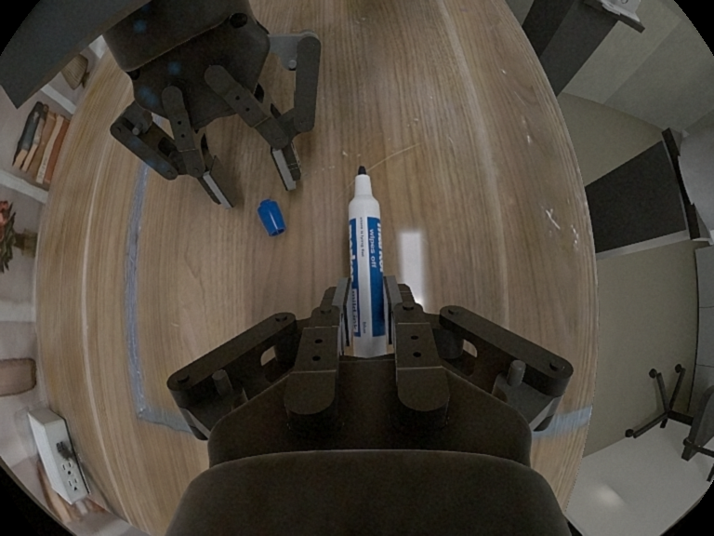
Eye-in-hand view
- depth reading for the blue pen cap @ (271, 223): 210 millimeters
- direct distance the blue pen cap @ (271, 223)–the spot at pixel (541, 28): 787 millimeters
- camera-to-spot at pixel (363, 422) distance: 62 millimeters
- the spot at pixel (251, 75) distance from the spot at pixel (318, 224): 127 millimeters
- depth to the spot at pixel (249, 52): 107 millimeters
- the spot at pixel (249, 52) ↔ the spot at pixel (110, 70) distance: 483 millimeters
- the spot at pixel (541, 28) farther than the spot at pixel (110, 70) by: 140 millimeters
